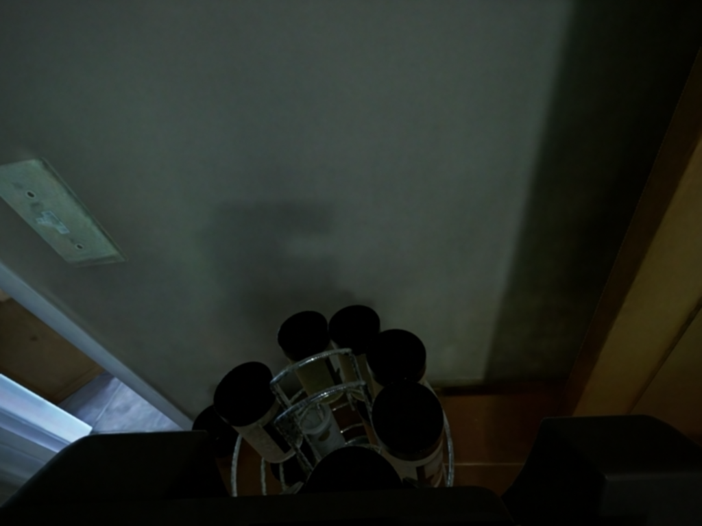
* **the seasoning rack seen at <284, 373> offset from fingertips (meters; use signs: + is right and up and forward):** -0.04, +0.01, +0.07
